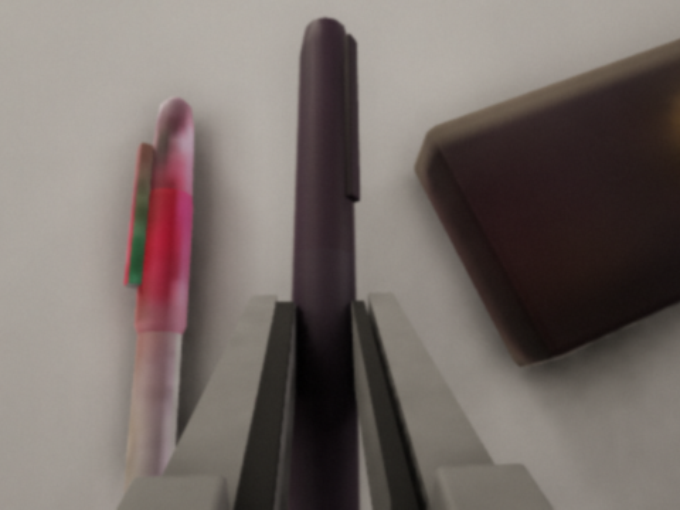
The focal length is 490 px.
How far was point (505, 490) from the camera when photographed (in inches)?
1.31

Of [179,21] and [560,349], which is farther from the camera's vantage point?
[179,21]

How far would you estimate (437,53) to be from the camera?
0.147m

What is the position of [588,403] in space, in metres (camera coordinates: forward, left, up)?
(0.117, -0.059, -0.035)

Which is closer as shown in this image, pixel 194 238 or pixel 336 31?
pixel 336 31

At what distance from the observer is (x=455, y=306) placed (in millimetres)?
122

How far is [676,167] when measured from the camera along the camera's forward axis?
0.112 meters

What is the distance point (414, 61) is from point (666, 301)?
9.3 centimetres

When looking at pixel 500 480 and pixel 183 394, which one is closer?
pixel 500 480

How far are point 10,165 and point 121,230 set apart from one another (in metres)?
0.036

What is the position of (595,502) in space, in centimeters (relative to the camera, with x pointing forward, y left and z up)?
(11.0, -5.7, -5.5)

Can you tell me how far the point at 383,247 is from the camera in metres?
0.126

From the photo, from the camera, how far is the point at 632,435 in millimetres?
115

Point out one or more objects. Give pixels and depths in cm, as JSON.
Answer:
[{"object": "dark brown block", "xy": [605, 207], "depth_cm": 10.8}]

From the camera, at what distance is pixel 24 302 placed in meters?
0.118

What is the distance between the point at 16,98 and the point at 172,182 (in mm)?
59

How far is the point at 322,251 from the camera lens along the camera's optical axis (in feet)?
0.264

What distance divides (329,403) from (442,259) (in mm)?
63
